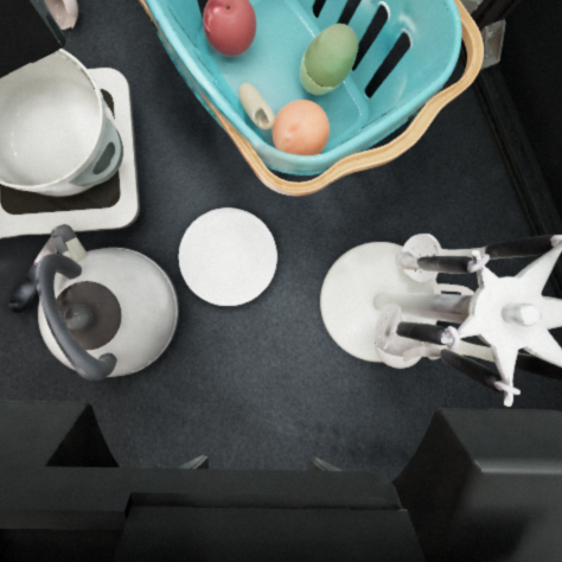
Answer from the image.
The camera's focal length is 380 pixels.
What's the distance to the white kettle at 128,283 from the camera position in centimetres? -> 32.7 cm
What's the distance from my viewpoint to the white utensil stand at 528,313 in centimetres? -> 18.0 cm
Seen from the camera, which is farther off, point 206,91 or the white plate at 235,275? -> the white plate at 235,275
How far does the utensils at 455,263 lie from the point of view of this shot in centimetres? -> 21.2 cm
distance camera point 351,420
Use centimetres. -> 39.7 cm
What depth would a depth sensor at the camera report for point 5,350 in centimetres? -> 37.7 cm
If I'm looking through this camera, how far away is point 115,26 in centimetres? -> 39.2 cm
From where the camera stands, is point 305,172 or point 324,288 closer? -> point 305,172
